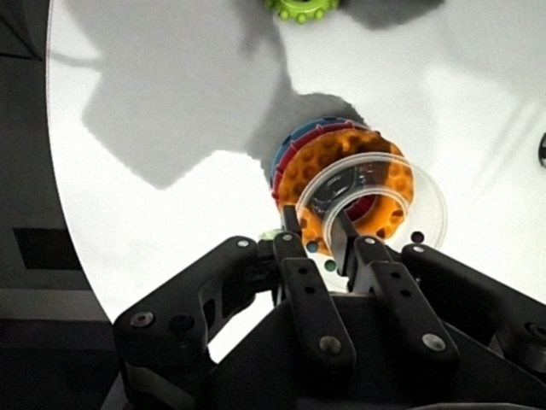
I'm wondering how far the point at (141, 60) is from the point at (402, 330). (in cm)
24.0

Need to know the nearer one: the point at (402, 330) or the point at (101, 264).
point at (402, 330)

The point at (434, 77) — depth (cm)?
23.0

Of the two, the point at (141, 60) and the point at (498, 153), which one is farther back?
point at (498, 153)

Which is further into the scene, the point at (377, 59) or the point at (529, 388)?
point at (377, 59)

Estimate, in the real 3D scene, the distance from the point at (434, 77) to the point at (498, 153). (in cm)
9.2

